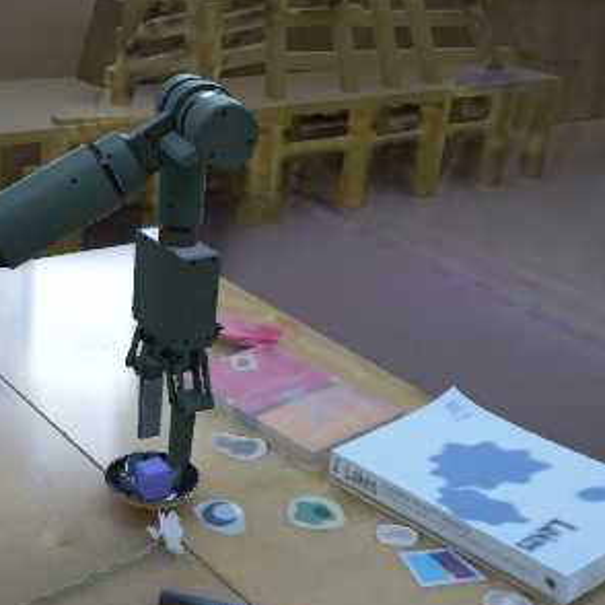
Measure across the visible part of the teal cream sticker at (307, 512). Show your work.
Actual size ≈ 5.7 cm
Opposite edges: (288, 512), (343, 512)
Size in pixels = 343 − 288 = 55 px
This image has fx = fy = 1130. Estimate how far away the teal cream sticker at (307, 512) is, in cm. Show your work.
Depth = focal length × actual size / size in pixels = 1130 × 5.7 / 55 = 117.1 cm
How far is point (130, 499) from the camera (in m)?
1.126
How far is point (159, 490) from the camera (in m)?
1.164
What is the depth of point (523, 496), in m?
1.142
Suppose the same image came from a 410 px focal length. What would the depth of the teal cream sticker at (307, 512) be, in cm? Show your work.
Depth = focal length × actual size / size in pixels = 410 × 5.7 / 55 = 42.5 cm
